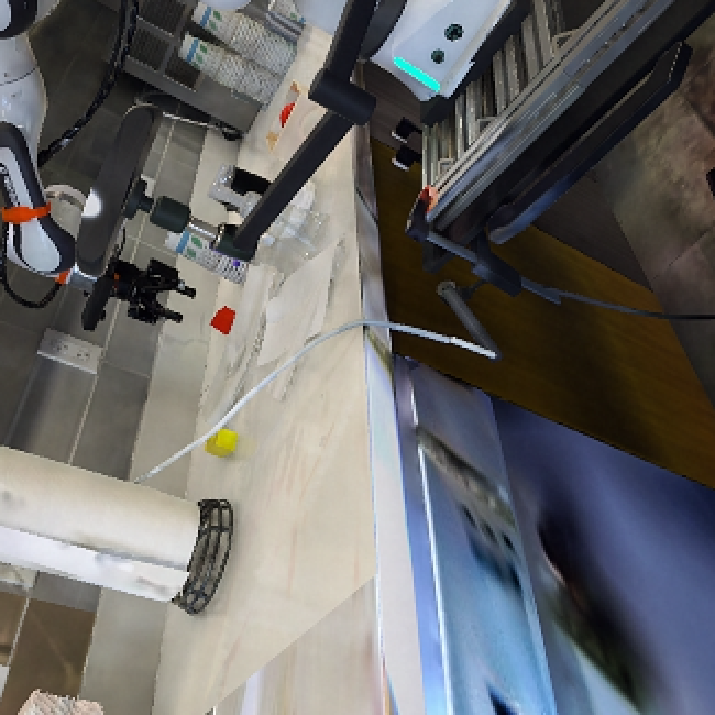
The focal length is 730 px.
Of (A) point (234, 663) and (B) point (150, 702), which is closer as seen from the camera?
(A) point (234, 663)

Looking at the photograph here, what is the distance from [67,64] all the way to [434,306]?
155.6 centimetres

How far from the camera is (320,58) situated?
65.03 inches

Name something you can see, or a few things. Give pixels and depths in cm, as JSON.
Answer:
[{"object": "white paper sheet", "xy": [276, 344], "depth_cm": 114.4}, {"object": "clear soap dispenser", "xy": [291, 225], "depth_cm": 111.4}, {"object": "white paper towel roll", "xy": [135, 544], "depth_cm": 93.4}]

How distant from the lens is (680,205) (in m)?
1.74

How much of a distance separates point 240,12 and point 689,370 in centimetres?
144.0

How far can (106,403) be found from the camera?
1.36 metres

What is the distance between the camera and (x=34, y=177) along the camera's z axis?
111.9 centimetres

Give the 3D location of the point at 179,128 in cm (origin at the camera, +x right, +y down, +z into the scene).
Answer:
(-52.5, -67.2, 212.7)

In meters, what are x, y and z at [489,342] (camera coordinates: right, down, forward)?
(0.167, -0.020, 0.934)

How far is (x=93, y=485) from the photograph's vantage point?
37.11 inches

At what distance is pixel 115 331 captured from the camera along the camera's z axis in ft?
4.87

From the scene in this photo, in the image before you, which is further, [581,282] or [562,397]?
[581,282]

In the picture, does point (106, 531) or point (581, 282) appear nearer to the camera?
point (106, 531)

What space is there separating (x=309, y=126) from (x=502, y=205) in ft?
2.10

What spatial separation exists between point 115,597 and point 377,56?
89.4 centimetres

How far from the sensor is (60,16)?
2.17m

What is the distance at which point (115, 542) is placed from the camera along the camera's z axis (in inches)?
36.31
